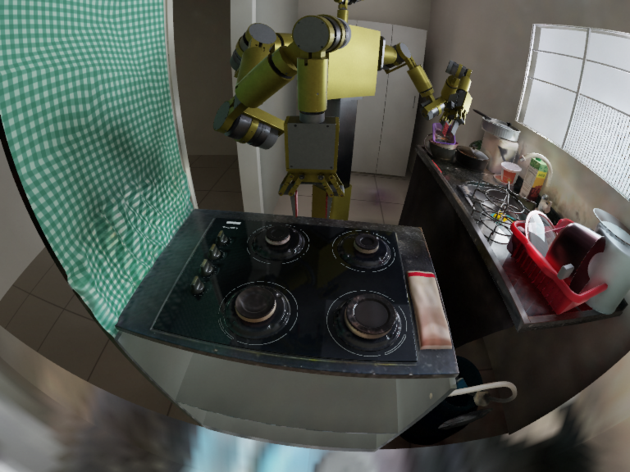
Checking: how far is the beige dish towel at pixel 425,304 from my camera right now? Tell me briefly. Somewhere near 25.3 inches.
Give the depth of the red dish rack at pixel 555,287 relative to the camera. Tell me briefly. The camera is 21.6 inches from the red dish rack at pixel 555,287.
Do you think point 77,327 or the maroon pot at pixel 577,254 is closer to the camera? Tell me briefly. Closer: the maroon pot at pixel 577,254
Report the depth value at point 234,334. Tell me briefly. About 22.6 inches from the camera.
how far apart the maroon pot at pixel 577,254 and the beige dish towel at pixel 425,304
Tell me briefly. Roughly 17.2 inches.
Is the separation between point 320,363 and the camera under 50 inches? yes
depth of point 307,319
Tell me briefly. Roughly 24.3 inches from the viewpoint.
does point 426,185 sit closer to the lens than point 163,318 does no
